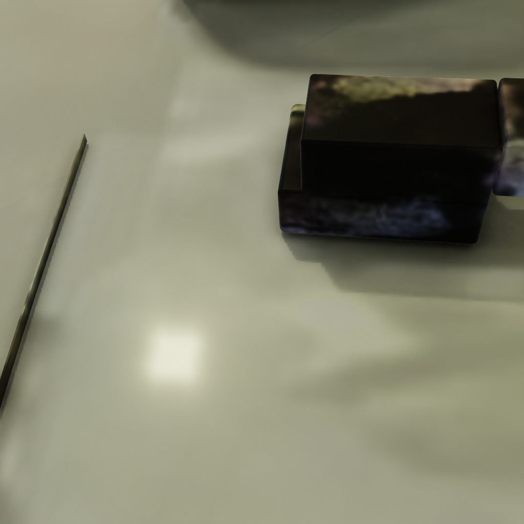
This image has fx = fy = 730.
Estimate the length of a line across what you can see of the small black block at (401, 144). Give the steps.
True size ≈ 6.6 cm
Edges: (399, 239), (403, 76)
Size in the image = √((403 - 399)² + (239 - 76)²) = 163 px
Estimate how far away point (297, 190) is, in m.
0.292
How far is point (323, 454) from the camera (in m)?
0.253
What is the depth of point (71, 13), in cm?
42.4
